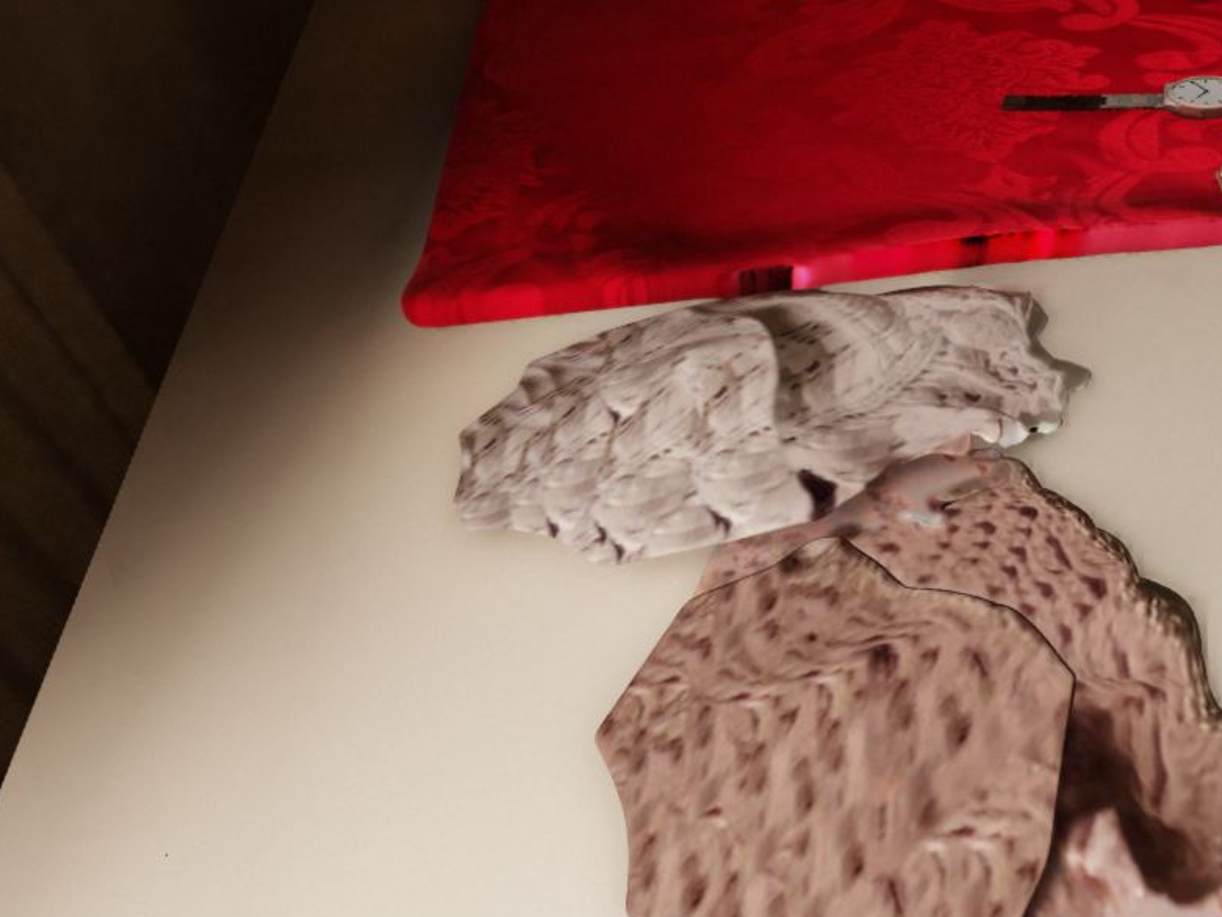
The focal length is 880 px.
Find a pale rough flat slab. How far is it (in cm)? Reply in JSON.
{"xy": [792, 385], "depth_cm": 39.7}
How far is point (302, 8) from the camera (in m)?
1.670
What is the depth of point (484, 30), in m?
0.834
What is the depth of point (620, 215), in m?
0.570
